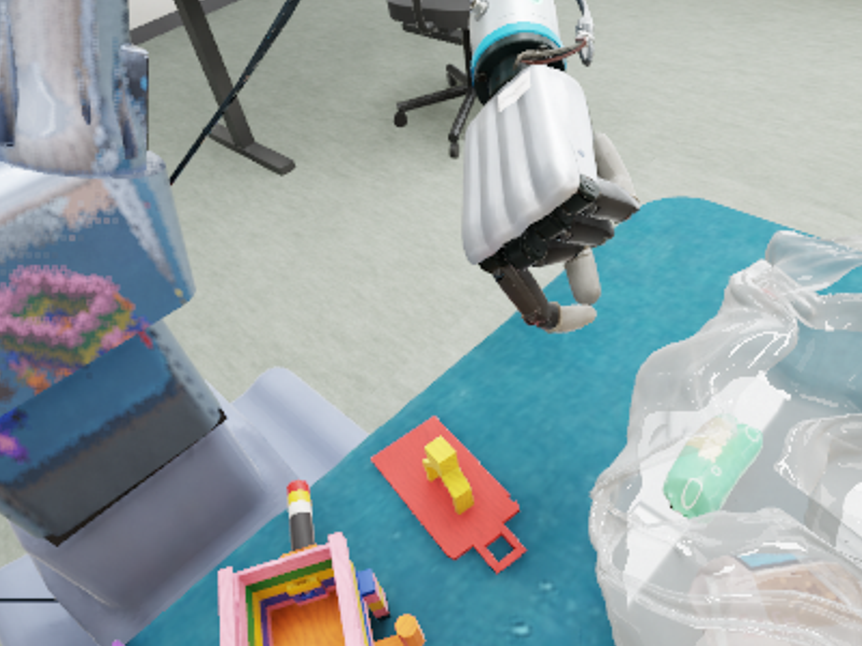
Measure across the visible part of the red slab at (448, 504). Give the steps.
Physical size: about 7.2 cm
Opposite edges: (423, 525), (489, 472)
Size in pixels = sqrt((489 - 423)^2 + (525 - 472)^2) = 85 px
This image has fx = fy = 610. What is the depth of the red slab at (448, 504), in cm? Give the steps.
Depth = focal length * physical size / size in pixels = 610 * 7.2 / 85 = 51.7 cm
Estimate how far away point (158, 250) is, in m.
0.43
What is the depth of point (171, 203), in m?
0.44
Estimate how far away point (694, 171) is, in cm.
202.0
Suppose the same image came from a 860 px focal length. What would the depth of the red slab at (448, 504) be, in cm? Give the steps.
Depth = focal length * physical size / size in pixels = 860 * 7.2 / 85 = 72.8 cm
